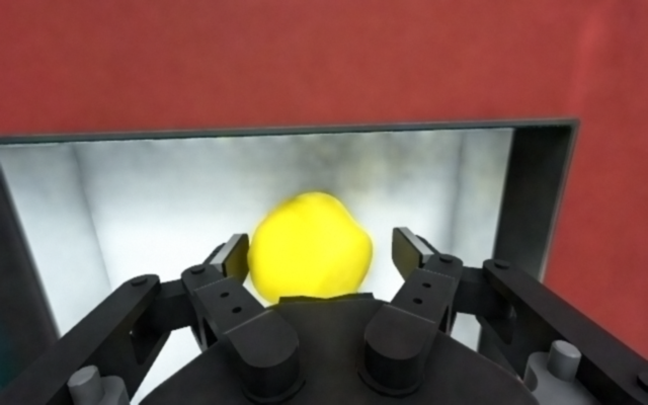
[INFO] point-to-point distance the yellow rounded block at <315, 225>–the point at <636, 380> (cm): 10.0
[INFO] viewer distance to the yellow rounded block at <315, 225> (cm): 12.0
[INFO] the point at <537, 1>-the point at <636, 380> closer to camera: point at <636, 380>
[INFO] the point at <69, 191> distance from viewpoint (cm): 14.9
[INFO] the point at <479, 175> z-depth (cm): 15.0
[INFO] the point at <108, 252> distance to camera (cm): 17.1
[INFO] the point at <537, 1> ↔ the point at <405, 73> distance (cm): 8.6
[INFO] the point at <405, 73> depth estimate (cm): 15.6
